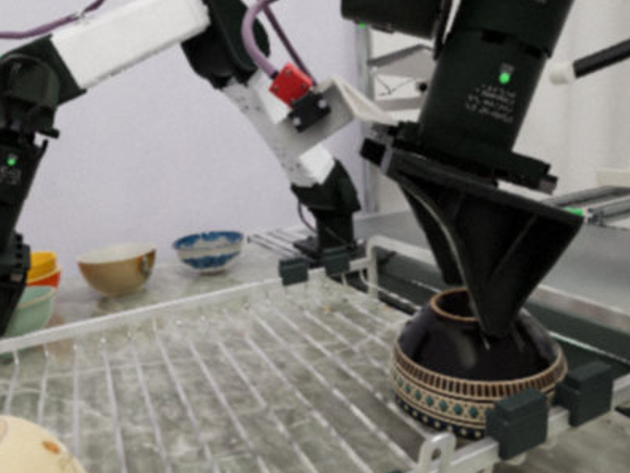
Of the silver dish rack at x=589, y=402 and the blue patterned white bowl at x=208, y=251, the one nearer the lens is the silver dish rack.
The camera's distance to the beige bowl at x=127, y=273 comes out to 66 cm.
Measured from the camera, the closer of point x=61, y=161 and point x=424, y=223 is point x=424, y=223.
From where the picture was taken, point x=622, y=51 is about 103 cm away.
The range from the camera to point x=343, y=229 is 74 cm.
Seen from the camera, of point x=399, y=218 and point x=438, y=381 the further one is point x=399, y=218.
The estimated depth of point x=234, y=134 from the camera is 97 cm.
